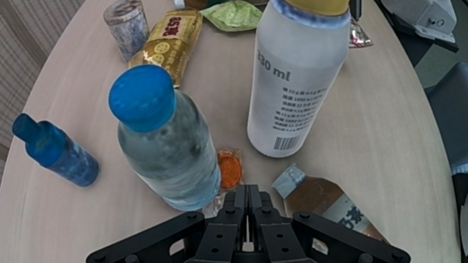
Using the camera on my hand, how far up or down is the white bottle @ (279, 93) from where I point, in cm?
up: 7cm
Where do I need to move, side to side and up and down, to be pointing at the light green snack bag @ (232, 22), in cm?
left: 2cm, up: 18cm
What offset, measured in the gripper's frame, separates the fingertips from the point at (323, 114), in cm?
right: 10cm, up: 5cm, forward: 16cm
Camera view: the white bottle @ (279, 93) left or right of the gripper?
right
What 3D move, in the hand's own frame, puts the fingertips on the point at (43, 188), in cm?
left: 27cm, down: 3cm, forward: 8cm
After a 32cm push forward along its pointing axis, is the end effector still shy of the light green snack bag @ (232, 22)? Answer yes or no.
no
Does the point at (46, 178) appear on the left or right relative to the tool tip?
left
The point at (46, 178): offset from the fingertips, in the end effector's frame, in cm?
left: 27cm, down: 2cm, forward: 9cm
